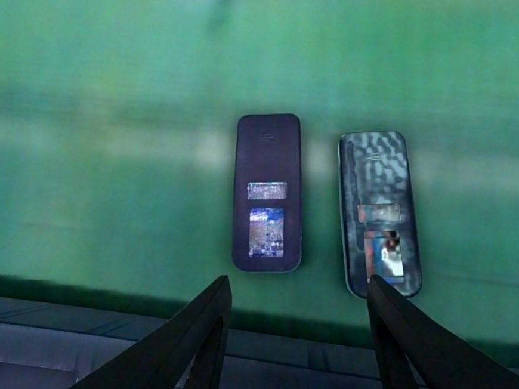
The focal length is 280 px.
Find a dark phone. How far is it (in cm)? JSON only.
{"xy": [364, 197], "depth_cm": 19.3}
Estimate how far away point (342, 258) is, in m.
0.201
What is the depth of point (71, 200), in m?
0.222
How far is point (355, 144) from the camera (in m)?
0.201
